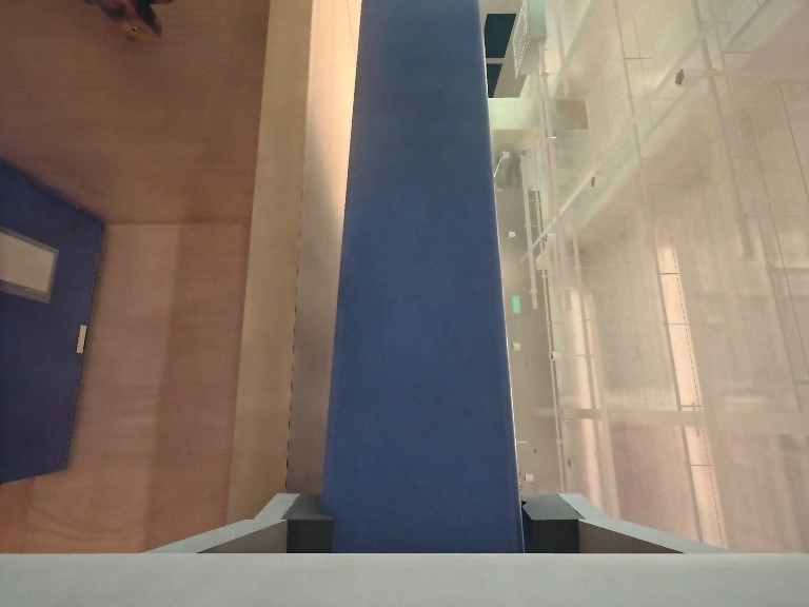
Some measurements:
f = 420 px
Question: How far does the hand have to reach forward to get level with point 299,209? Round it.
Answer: 5 centimeters

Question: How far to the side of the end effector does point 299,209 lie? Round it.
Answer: left 4 centimeters

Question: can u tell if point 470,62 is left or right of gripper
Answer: right

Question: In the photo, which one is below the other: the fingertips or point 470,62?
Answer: the fingertips

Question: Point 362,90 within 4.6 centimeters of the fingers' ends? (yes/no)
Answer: no

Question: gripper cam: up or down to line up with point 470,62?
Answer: up

